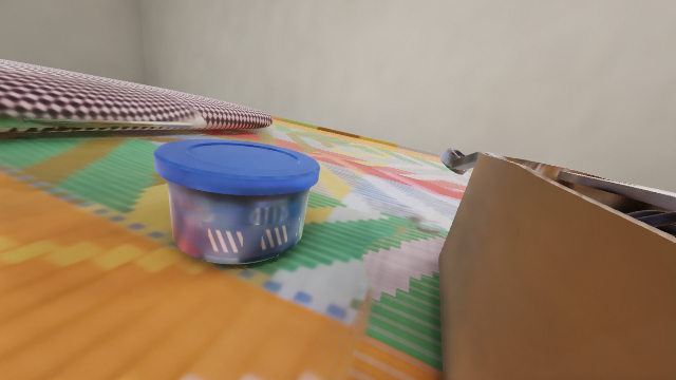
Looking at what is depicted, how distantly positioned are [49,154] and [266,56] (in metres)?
1.513

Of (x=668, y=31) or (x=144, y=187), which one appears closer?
(x=144, y=187)

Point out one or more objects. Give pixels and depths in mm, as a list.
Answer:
- silver ring spanner [469,160]: 166 mm
- maroon checked pillow [74,98]: 281 mm

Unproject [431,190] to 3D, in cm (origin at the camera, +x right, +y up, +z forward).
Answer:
(17.0, -0.1, 40.5)

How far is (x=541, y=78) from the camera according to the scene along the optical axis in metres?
1.076

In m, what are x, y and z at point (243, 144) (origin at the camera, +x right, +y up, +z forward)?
(-0.076, 0.037, 0.180)

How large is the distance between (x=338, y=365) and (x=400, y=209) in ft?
0.677

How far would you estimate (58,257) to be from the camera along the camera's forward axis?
4.61 inches

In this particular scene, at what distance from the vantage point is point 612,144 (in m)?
1.057

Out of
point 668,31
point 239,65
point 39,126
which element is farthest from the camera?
point 239,65

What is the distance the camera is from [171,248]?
0.137 m

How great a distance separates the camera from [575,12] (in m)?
0.984

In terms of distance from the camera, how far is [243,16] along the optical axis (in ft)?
4.765

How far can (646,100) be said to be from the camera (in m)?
0.985

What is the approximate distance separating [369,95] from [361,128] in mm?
194

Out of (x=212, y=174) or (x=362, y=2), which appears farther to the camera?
(x=362, y=2)

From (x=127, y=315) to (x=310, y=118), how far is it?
1.494 m

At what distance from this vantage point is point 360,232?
0.199 metres
